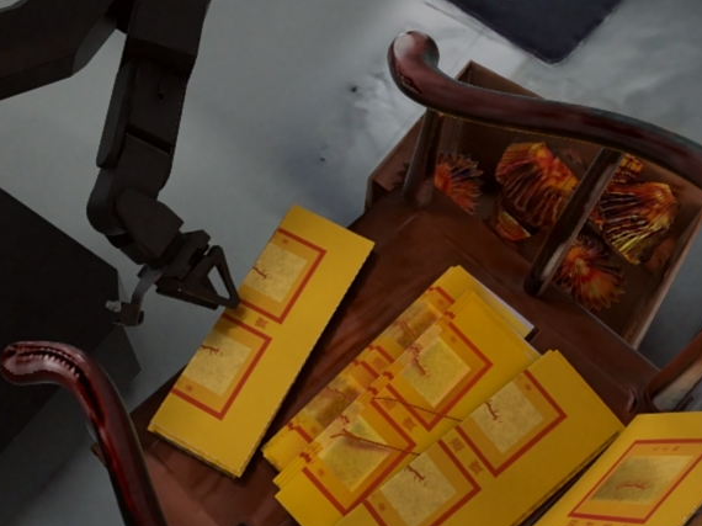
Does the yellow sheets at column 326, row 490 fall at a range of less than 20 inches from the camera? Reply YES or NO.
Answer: NO
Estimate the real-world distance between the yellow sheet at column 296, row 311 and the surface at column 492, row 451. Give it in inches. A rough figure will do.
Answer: approximately 11 inches
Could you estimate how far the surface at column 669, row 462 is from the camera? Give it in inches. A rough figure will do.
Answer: approximately 37 inches
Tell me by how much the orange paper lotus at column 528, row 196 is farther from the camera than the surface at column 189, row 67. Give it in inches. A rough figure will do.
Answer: approximately 15 inches
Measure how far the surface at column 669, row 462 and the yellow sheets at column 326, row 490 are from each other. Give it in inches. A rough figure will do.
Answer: approximately 14 inches
